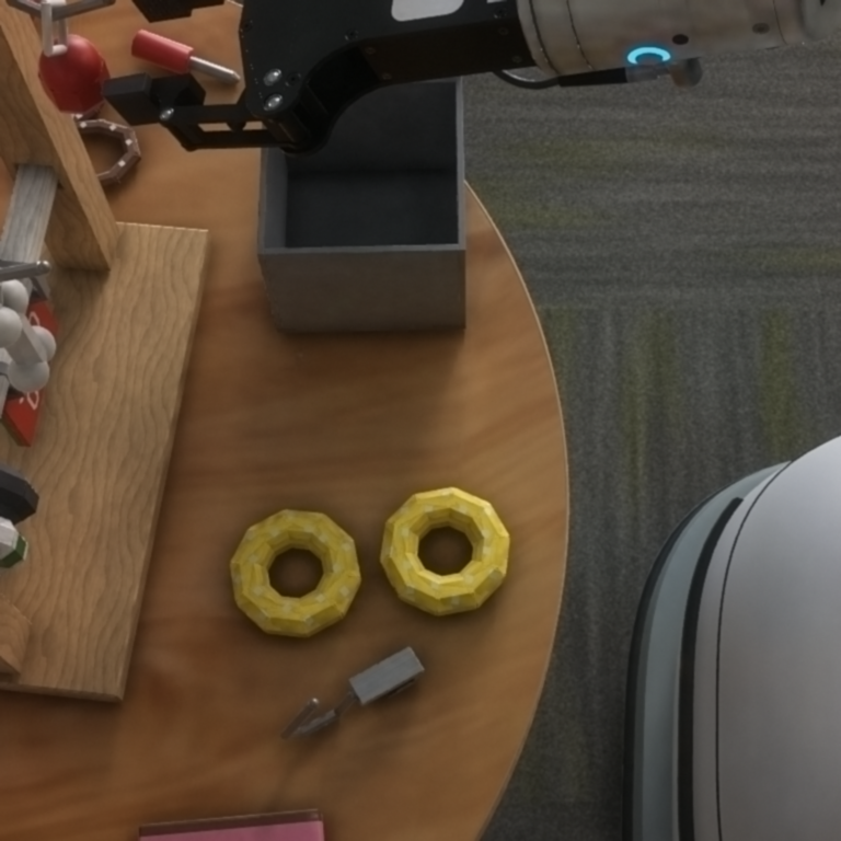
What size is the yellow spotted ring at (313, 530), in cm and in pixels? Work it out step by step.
Real span ≈ 5.6 cm
Opposite edges: (236, 604), (353, 543)
Apparent span = √((353 − 236)² + (604 − 543)²) = 132 px
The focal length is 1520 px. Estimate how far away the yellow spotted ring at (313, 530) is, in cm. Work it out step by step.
Distance = focal length × real span ÷ apparent span = 1520 × 5.6 ÷ 132 = 64.5 cm
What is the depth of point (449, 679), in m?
0.641
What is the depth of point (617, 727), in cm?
139.8
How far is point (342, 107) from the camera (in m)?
0.501
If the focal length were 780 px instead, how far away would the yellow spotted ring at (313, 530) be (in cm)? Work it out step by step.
Distance = focal length × real span ÷ apparent span = 780 × 5.6 ÷ 132 = 33.1 cm
